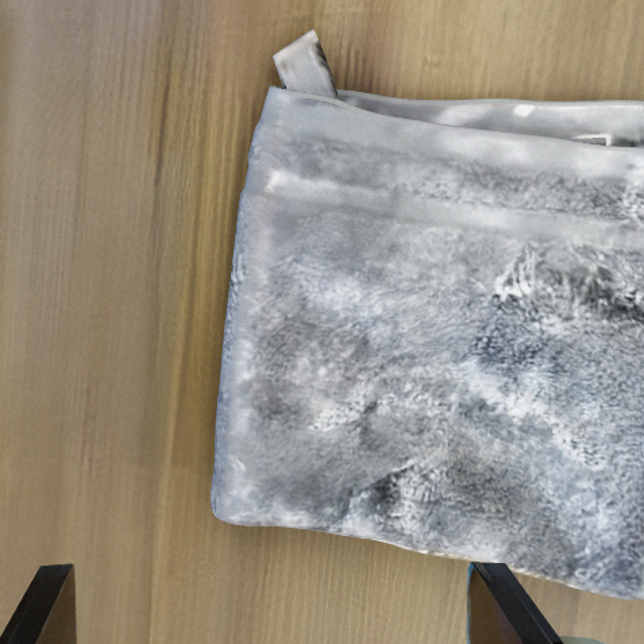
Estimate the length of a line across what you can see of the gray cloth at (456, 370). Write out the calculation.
Physical span ≈ 17.7 cm
Opposite edges: (421, 553), (509, 98)
Apparent span = √((509 − 421)² + (553 − 98)²) = 463 px
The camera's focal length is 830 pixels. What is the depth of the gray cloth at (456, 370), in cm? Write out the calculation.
Distance = focal length × physical span ÷ apparent span = 830 × 17.7 ÷ 463 = 31.7 cm
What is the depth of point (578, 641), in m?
0.153
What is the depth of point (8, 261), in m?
0.366
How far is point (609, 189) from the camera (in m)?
0.305
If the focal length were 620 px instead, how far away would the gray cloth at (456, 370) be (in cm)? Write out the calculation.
Distance = focal length × physical span ÷ apparent span = 620 × 17.7 ÷ 463 = 23.7 cm
